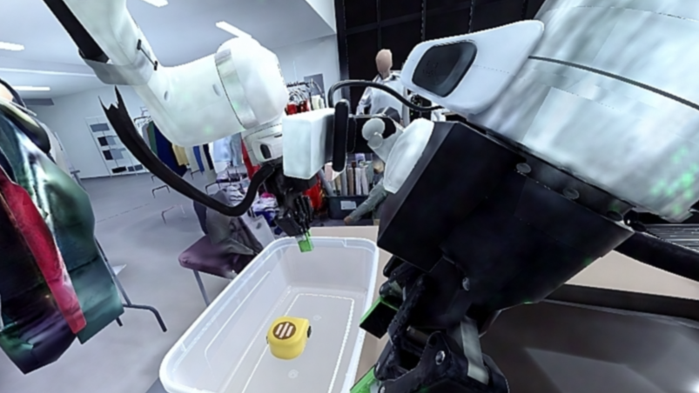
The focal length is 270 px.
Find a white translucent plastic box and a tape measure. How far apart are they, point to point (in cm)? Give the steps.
White translucent plastic box: at (235, 390), depth: about 36.6 cm
Tape measure: at (282, 345), depth: about 38.2 cm
Difference in the image plane: about 8.3 cm
Depth difference = 38.2 - 36.6 = 1.6 cm
Distance = sqrt(difference in the image plane^2 + depth difference^2) = sqrt(8.3^2 + 1.6^2) = 8.5 cm
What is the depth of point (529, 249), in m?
0.11
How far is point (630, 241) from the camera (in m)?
0.18
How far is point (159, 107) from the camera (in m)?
0.31
